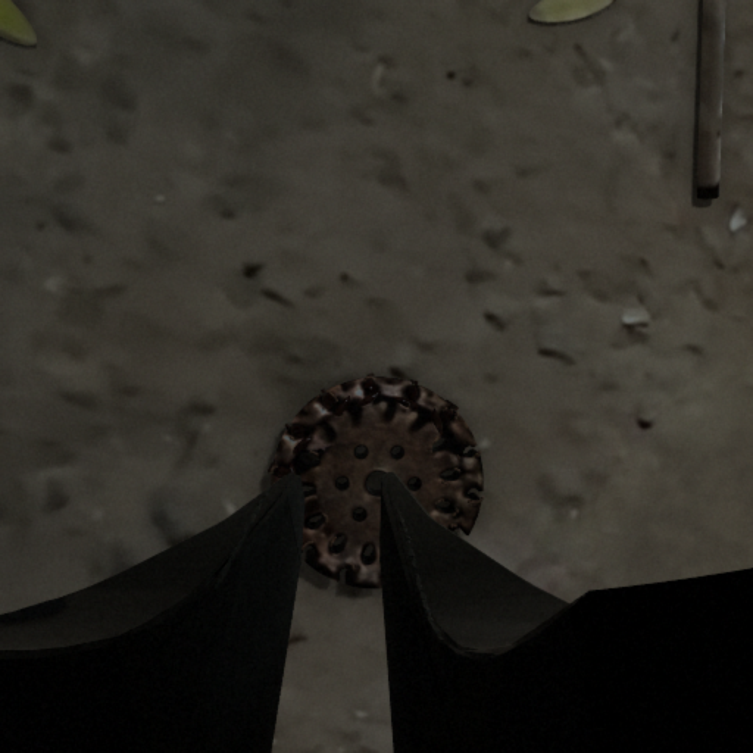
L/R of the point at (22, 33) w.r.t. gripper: left
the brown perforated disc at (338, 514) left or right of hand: left
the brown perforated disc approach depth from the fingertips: 102mm
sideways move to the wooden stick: 201mm to the right
